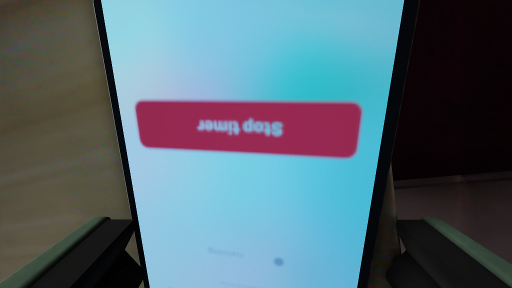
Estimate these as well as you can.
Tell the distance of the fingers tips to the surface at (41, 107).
3.6 inches

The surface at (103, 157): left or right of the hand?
Left

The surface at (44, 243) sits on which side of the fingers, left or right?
Left

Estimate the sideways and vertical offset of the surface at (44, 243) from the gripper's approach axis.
Left by 4.0 inches / down by 0.9 inches

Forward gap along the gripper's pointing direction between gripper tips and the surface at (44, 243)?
0.5 inches

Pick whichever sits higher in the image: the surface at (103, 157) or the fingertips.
The surface at (103, 157)

